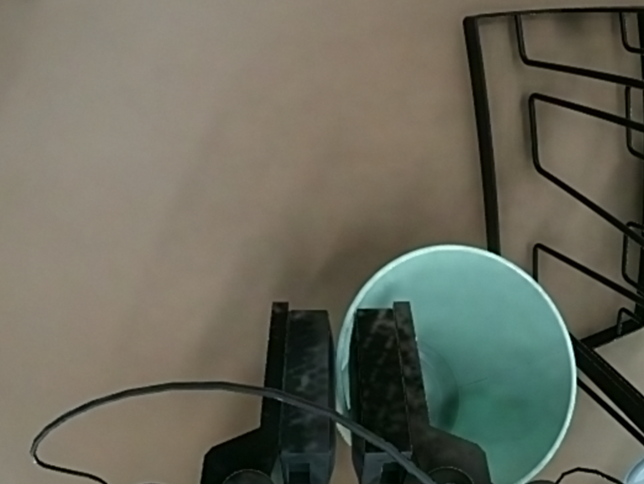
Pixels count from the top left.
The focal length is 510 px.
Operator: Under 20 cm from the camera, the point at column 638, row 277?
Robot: nope
